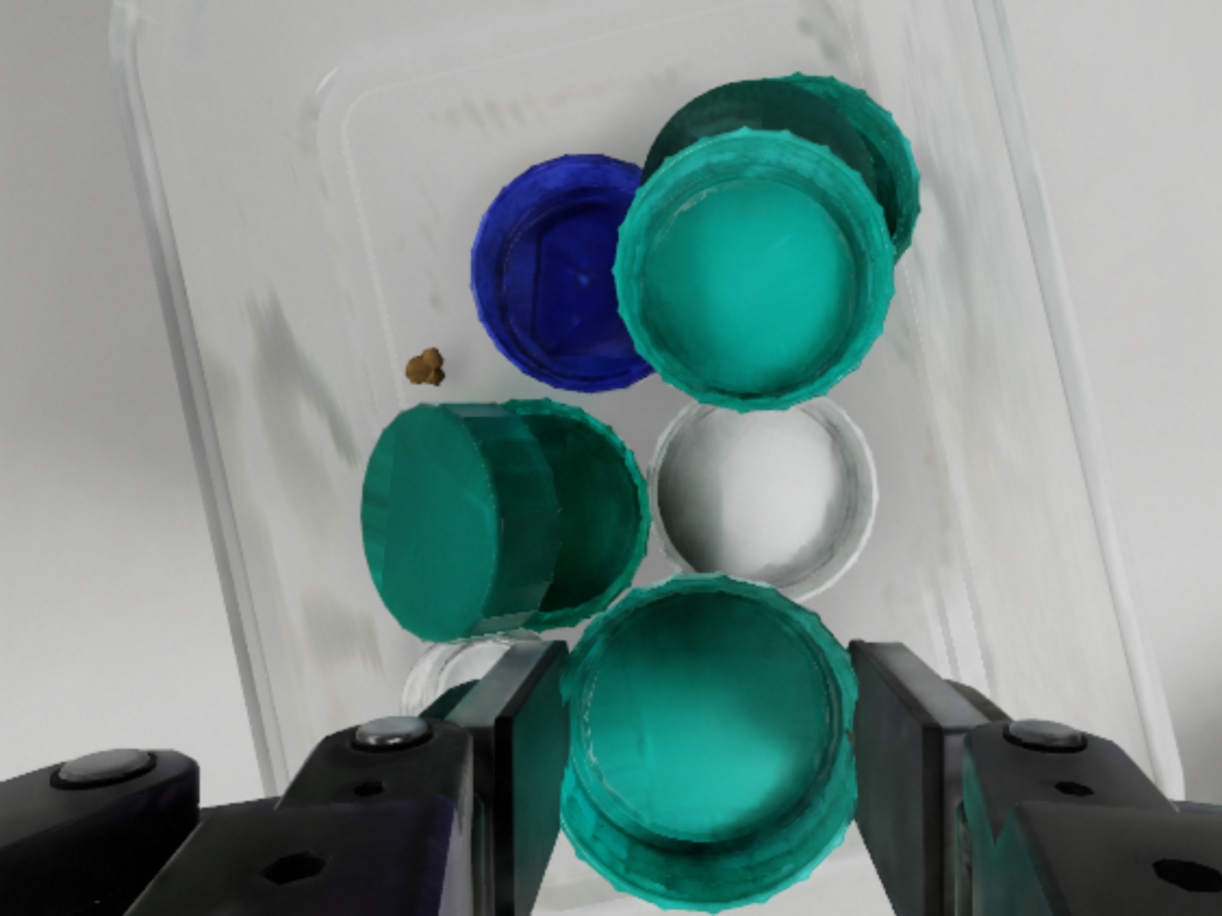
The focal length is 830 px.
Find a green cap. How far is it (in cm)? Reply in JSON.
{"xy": [747, 687], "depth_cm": 11.2}
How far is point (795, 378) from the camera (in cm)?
13.0
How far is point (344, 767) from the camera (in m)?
0.058
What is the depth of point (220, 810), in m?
0.065
